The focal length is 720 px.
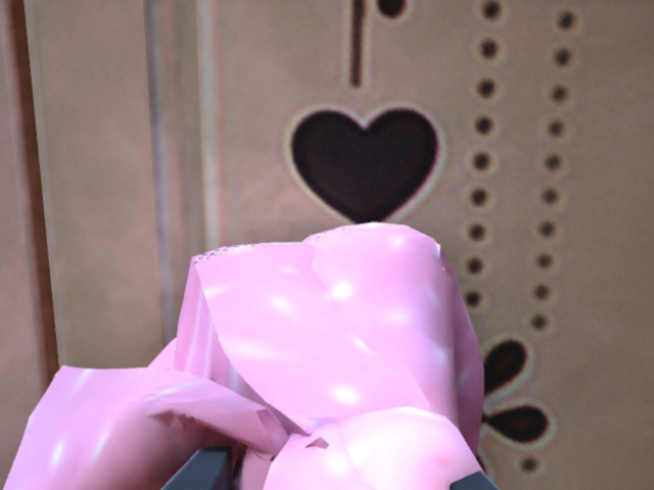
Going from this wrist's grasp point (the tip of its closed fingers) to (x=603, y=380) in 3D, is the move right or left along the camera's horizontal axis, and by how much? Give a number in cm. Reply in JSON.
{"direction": "right", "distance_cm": 7.3}

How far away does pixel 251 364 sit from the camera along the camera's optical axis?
4.15 inches

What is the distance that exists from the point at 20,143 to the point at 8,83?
0.50 inches

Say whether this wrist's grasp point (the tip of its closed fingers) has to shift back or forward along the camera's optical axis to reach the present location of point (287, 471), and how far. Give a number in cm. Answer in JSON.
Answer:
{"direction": "back", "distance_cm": 2.1}

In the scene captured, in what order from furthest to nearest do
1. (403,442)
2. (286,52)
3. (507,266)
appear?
(507,266)
(286,52)
(403,442)

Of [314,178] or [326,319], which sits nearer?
[326,319]

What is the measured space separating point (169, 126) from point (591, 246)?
10.6 centimetres

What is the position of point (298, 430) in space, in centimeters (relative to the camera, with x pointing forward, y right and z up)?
(10.0, -0.4, -2.6)

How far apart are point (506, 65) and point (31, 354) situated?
0.13 m

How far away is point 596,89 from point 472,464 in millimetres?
110

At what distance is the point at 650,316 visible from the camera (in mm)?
187

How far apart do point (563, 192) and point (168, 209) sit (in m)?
0.09

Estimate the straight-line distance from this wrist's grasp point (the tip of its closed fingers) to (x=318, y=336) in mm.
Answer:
20

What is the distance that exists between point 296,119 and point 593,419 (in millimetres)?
113

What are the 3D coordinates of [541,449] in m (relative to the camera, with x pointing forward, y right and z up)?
(0.193, 0.057, -0.055)

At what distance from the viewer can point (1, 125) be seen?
15.3 centimetres

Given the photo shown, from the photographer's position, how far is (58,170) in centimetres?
15.7

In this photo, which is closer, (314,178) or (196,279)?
(196,279)

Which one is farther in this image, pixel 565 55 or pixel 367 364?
pixel 565 55

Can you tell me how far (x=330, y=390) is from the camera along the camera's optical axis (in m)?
0.10

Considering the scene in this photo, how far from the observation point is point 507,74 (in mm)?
165

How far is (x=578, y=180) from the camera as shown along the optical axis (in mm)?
174

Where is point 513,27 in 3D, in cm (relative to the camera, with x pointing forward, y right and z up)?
(16.2, 4.2, 4.9)

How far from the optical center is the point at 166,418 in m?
0.10

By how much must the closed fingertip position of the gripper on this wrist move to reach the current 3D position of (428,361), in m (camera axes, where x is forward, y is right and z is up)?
(0.007, 0.016, 0.014)

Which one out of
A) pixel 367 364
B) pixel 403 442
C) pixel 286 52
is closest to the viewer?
pixel 403 442

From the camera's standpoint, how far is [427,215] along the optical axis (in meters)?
0.17
